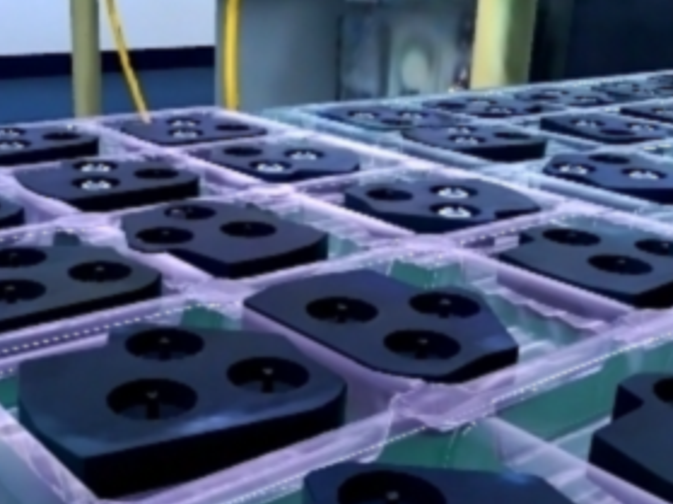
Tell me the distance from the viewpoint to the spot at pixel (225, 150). ~0.303m
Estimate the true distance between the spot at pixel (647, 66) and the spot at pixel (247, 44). ~0.326m
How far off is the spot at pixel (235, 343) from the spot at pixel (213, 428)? ~0.029m
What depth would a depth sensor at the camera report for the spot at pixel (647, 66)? ~0.675m
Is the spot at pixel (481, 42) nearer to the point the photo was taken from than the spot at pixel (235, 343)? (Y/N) N
